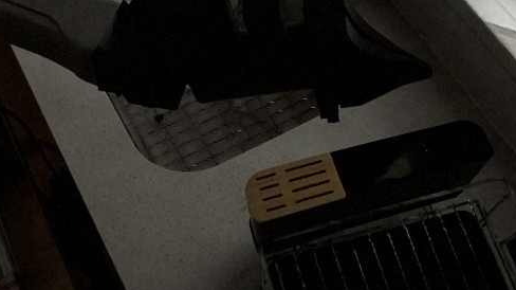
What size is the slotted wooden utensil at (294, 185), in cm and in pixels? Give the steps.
Physical size: about 10.9 cm
Edge pixels: (247, 200), (338, 173)
Size in pixels = sqrt((338 - 247)^2 + (200 - 173)^2) = 95 px
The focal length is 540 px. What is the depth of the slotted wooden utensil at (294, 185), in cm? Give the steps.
Distance from the camera = focal length * physical size / size in pixels = 540 * 10.9 / 95 = 62.0 cm
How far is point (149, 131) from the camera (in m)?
1.107
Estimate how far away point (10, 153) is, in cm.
89.4
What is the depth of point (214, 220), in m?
0.790
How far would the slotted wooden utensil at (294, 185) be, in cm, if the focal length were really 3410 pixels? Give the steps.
Distance from the camera = focal length * physical size / size in pixels = 3410 * 10.9 / 95 = 391.3 cm
